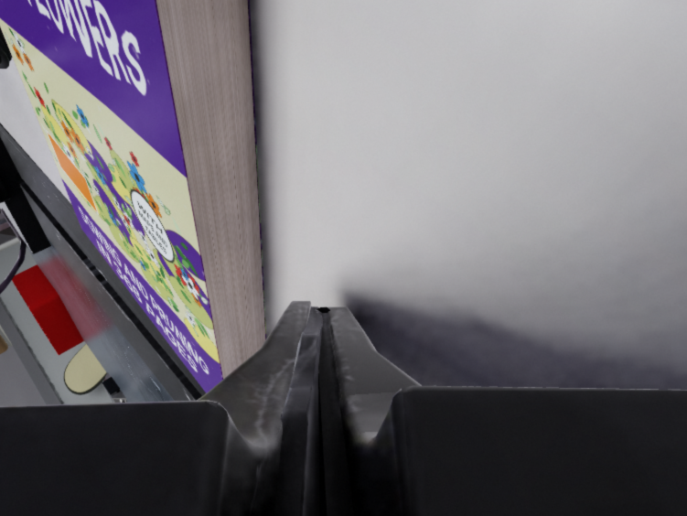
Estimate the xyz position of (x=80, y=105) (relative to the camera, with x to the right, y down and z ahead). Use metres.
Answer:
(-0.078, -0.045, 0.178)

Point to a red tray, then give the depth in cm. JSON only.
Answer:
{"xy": [31, 294], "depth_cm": 97.4}

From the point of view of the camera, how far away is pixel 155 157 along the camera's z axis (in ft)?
0.475

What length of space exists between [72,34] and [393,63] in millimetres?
96

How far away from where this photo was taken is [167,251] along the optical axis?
181 millimetres

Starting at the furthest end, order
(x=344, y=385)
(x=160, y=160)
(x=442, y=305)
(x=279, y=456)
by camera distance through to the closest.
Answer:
1. (x=160, y=160)
2. (x=442, y=305)
3. (x=344, y=385)
4. (x=279, y=456)

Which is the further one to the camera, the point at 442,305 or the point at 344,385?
the point at 442,305

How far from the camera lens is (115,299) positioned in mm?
466

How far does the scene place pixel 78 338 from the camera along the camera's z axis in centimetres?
103.6

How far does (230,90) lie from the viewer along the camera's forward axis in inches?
4.98

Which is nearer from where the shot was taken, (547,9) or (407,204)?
(547,9)

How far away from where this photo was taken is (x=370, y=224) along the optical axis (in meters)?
0.121

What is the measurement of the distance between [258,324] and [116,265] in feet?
0.331

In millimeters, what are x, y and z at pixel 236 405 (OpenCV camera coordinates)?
(-13, 19, 76)

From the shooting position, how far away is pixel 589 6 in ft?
0.211

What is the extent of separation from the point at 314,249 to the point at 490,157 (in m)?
0.069

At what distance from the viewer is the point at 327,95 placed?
0.111m
